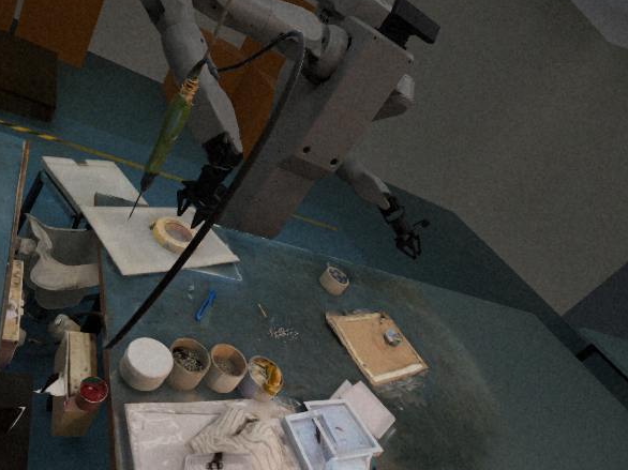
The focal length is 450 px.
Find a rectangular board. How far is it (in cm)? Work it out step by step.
Position in the image: (369, 334)
Endpoints: (351, 312), (410, 390)
Size in pixels = √((410 - 351)² + (390 - 312)²) = 98 px
Real size ≈ 28.8 cm
Depth = focal length · real size / size in pixels = 450 · 28.8 / 98 = 132.2 cm
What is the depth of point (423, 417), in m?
1.213
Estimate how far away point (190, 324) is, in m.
1.022
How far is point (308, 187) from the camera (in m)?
1.619
